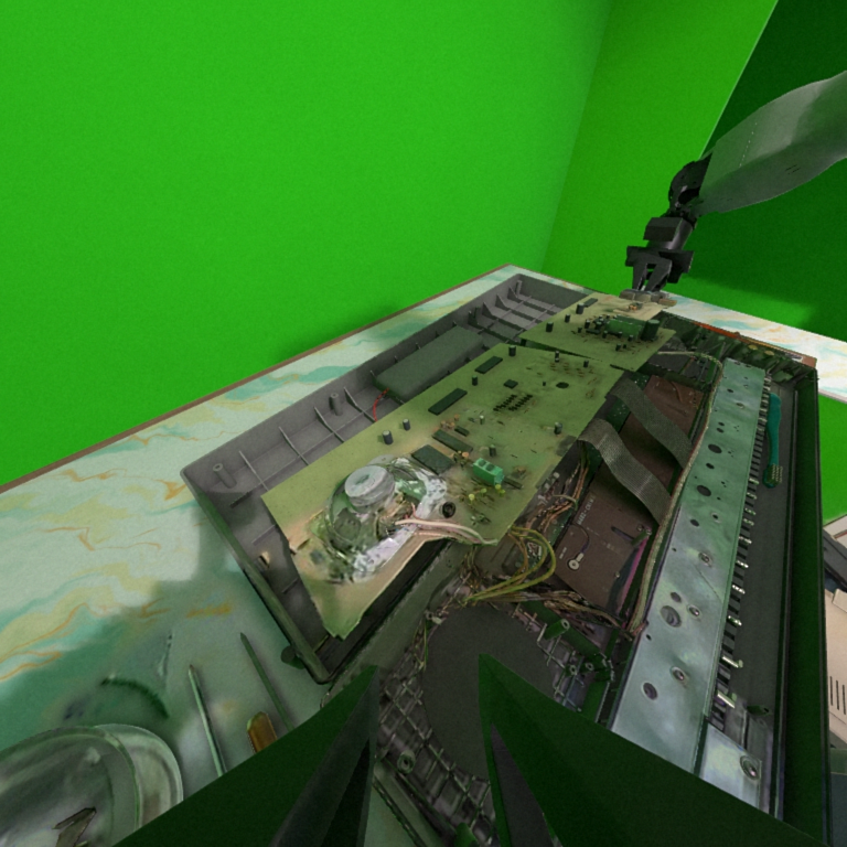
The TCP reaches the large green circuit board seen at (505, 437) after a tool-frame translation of 0.082 m to the right, 0.070 m up and 0.226 m forward.
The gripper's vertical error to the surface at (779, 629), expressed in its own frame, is 0.084 m down.
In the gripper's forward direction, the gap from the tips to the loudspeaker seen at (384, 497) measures 0.158 m.
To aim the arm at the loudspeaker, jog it 0.032 m to the left and 0.022 m up.
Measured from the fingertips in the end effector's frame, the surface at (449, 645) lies 0.019 m to the right, 0.092 m down and 0.163 m forward.
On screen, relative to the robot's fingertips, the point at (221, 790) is lower.
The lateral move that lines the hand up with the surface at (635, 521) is 0.205 m to the right.
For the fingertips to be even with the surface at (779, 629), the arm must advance 0.170 m.
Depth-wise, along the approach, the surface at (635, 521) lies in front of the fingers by 0.219 m.
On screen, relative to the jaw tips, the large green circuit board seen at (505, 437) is higher.
